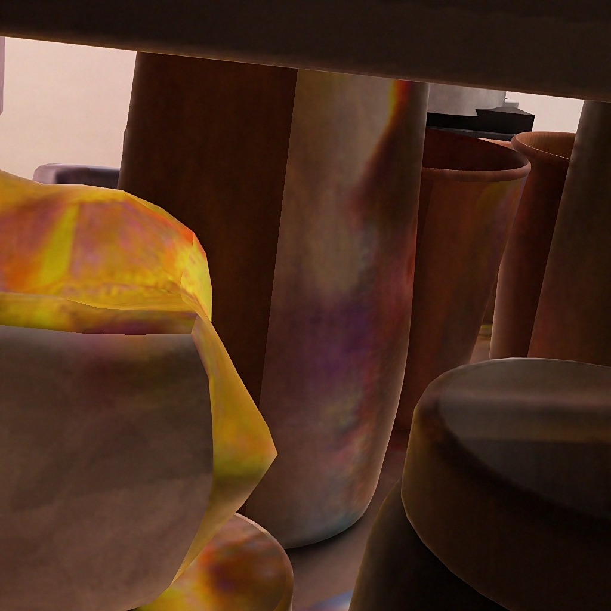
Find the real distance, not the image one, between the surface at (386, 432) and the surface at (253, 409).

Around 5.6 inches.

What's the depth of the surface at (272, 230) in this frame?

Its depth is about 11.2 inches.

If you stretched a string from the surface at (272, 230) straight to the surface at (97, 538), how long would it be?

I'd say 4.9 inches.

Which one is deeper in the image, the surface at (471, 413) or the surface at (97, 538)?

the surface at (97, 538)

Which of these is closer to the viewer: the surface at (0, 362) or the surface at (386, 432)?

The surface at (0, 362).

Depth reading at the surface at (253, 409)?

Roughly 8.1 inches from the viewpoint.

